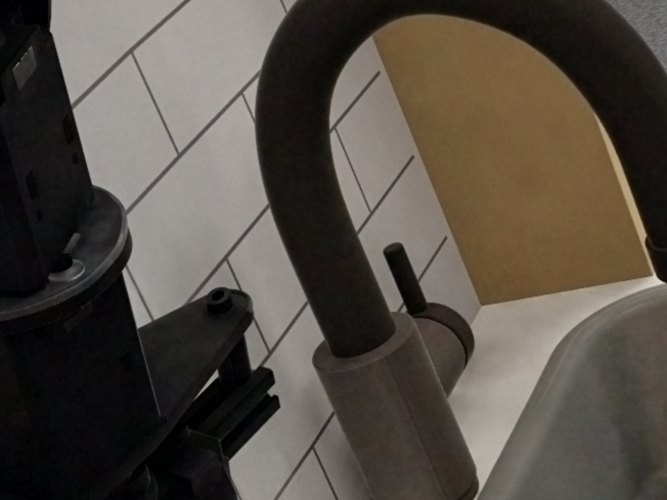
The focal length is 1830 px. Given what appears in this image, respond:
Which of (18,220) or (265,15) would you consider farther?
(265,15)

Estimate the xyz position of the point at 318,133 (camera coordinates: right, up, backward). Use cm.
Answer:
(-0.5, 3.6, -56.8)

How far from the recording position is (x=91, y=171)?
0.54m

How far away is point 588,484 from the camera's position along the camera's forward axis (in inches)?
25.91

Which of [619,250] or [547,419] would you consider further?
[619,250]

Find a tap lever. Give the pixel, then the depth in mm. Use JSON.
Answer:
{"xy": [413, 294], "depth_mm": 640}

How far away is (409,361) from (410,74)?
0.517 ft

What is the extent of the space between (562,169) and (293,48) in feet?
0.63

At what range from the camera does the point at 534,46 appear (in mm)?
522

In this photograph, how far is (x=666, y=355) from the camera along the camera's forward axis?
2.276 feet

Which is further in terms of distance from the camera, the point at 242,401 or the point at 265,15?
the point at 265,15

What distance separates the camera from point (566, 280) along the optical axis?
734 millimetres

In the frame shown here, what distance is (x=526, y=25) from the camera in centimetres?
51.7

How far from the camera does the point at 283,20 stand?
0.55 metres

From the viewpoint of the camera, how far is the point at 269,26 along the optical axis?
25.34 inches

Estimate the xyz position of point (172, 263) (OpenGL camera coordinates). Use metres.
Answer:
(-0.050, -0.004, -0.566)

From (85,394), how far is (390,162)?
1.329 feet

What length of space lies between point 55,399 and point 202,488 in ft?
0.16
